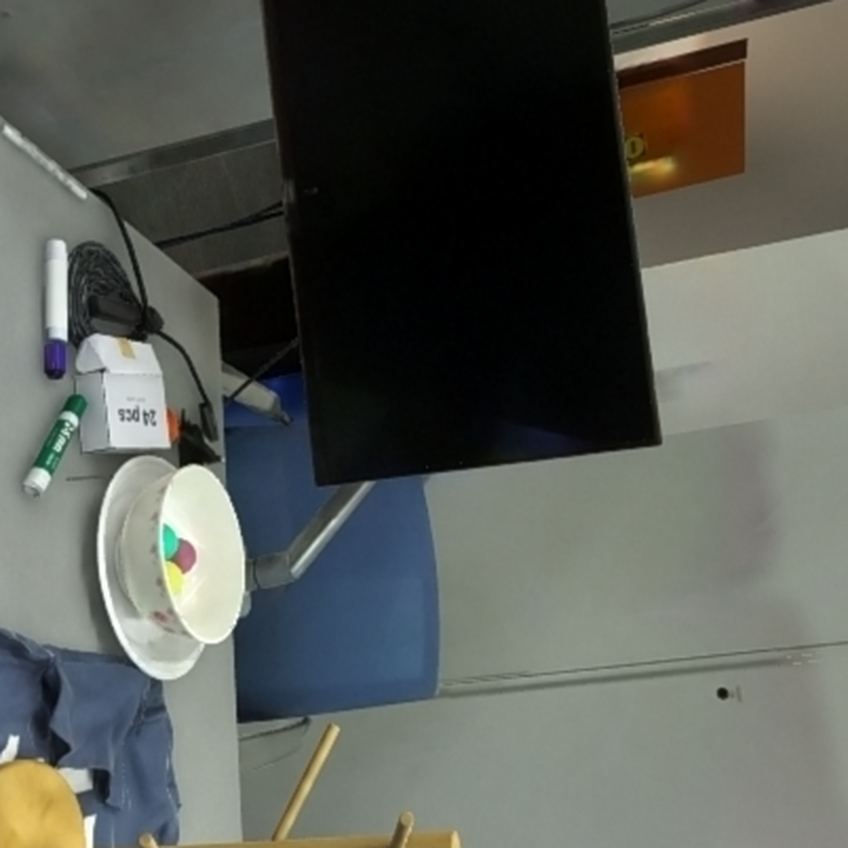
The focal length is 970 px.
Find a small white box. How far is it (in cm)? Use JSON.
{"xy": [121, 410], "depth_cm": 93.3}
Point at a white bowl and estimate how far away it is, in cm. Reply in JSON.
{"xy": [199, 494], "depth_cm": 101.9}
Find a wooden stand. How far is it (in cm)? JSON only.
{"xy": [34, 846], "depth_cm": 74.7}
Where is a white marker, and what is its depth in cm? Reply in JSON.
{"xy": [53, 334], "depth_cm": 87.5}
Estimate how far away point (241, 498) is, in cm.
161.7
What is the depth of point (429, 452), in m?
1.013
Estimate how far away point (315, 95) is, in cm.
106.9
